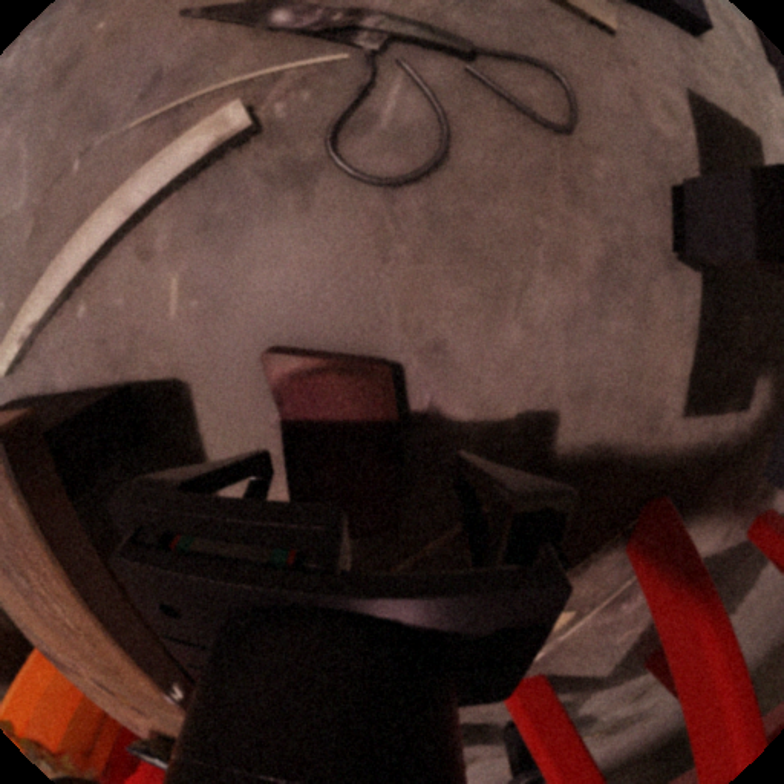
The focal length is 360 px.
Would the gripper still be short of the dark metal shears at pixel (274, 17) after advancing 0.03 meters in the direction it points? no
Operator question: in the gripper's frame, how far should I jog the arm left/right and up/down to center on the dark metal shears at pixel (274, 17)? Aligning the claw with the dark metal shears at pixel (274, 17) in gripper coordinates takes 0.044 meters left and 0.226 meters up.
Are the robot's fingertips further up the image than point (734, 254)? No.
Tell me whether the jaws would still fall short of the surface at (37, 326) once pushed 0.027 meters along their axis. no
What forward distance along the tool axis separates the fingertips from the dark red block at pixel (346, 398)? The dark red block at pixel (346, 398) is 0.005 meters ahead.
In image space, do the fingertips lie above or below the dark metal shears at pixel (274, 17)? The fingertips appear below the dark metal shears at pixel (274, 17) in the frame.
